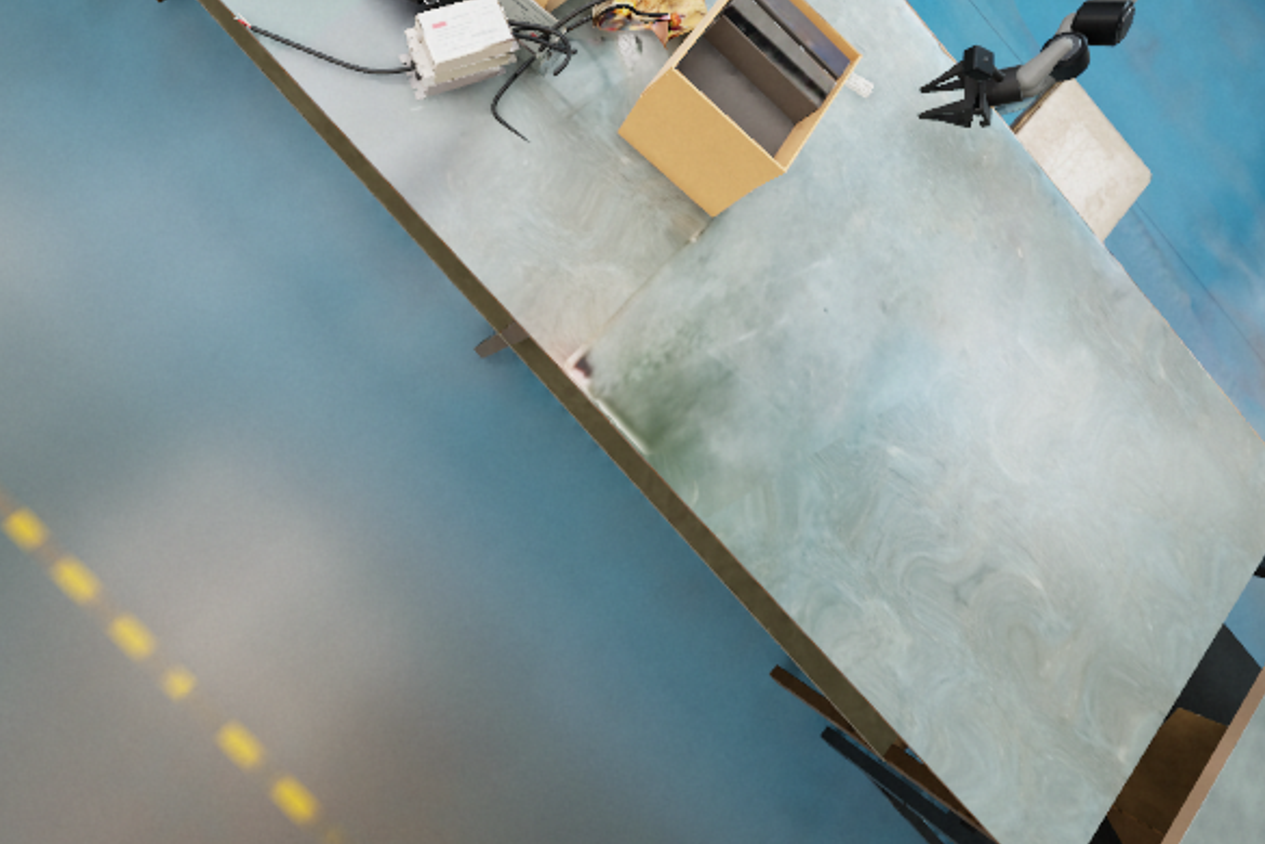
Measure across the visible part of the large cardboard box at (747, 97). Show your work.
Actual size ≈ 22.1 cm
Opposite edges: (684, 41), (801, 145)
Apparent size = √((801 - 684)² + (145 - 41)²) = 157 px
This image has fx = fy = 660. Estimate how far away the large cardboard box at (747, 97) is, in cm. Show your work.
Depth = focal length × actual size / apparent size = 660 × 22.1 / 157 = 92.9 cm
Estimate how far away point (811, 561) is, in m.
1.10
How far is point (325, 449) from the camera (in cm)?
173.5
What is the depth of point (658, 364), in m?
1.07
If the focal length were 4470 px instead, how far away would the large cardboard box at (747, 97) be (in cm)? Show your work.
Depth = focal length × actual size / apparent size = 4470 × 22.1 / 157 = 629.2 cm
